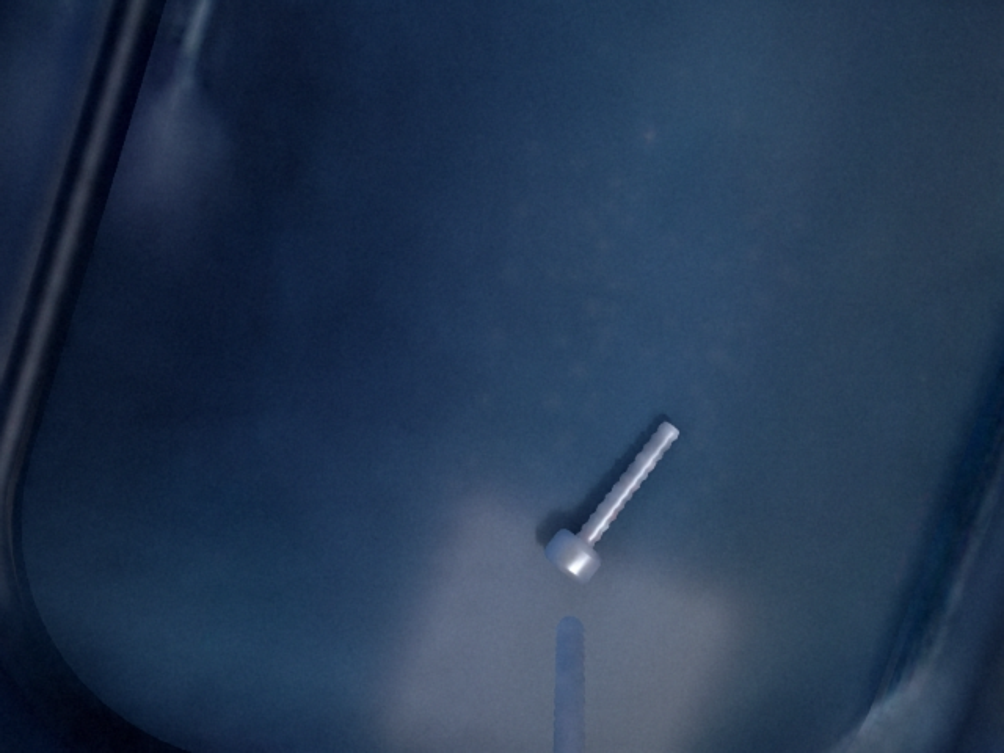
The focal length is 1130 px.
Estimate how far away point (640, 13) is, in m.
0.17
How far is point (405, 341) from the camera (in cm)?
16.7
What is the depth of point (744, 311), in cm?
17.3
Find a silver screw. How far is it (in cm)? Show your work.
Position in the image: (579, 551)
Edges: (561, 571), (671, 425)
Size in pixels = √((671 - 561)² + (571 - 425)²) = 183 px
Real size ≈ 2.7 cm
Depth = focal length × real size / size in pixels = 1130 × 2.7 / 183 = 16.7 cm
